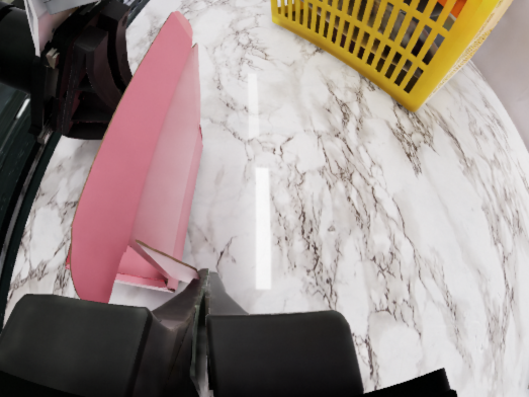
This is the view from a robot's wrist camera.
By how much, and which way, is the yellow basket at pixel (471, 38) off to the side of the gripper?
Right by 23.1 cm.
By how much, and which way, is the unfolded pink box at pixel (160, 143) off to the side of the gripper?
Left by 1.9 cm.
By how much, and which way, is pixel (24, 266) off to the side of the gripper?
Left by 17.2 cm.
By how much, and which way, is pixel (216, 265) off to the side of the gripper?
Right by 0.2 cm.
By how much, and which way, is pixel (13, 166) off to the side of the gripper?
Left by 23.4 cm.
